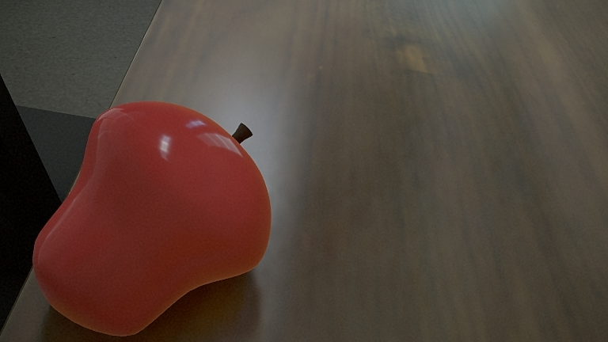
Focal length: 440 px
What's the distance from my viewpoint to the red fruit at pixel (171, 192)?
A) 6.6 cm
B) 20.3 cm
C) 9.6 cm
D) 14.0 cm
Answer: C)
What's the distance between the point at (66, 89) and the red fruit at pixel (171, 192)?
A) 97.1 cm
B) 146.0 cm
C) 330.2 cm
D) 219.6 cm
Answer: B)
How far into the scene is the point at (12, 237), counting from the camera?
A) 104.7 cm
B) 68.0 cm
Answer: B)
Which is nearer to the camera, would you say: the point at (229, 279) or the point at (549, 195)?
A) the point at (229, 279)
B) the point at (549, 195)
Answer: A)
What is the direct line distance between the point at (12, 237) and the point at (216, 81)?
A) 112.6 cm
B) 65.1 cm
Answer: B)
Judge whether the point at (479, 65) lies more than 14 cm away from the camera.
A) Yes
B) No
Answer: A)
